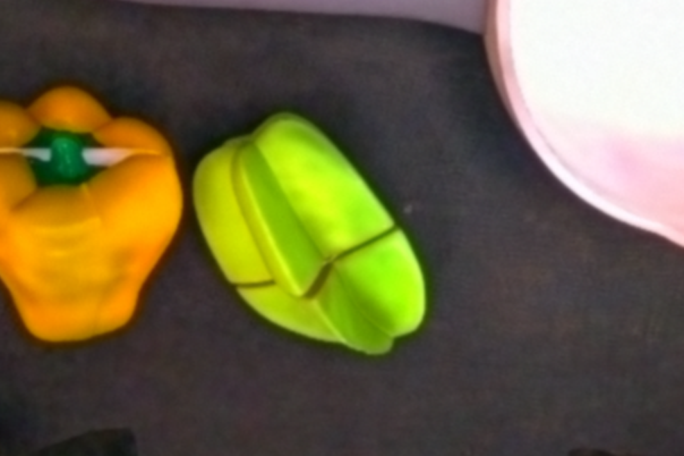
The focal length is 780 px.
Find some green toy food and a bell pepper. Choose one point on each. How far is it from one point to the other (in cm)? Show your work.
Green toy food: at (290, 188), depth ≈ 18.1 cm
Bell pepper: at (34, 238), depth ≈ 16.2 cm
Difference across the image ≈ 5.4 cm
Depth difference = 18.1 - 16.2 = 1.9 cm
Total distance = √(difference across the image² + depth difference²) = √(5.4² + 1.9²) = 5.7 cm
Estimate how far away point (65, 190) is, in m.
0.167
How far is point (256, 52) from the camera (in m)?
0.192
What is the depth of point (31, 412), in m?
0.255
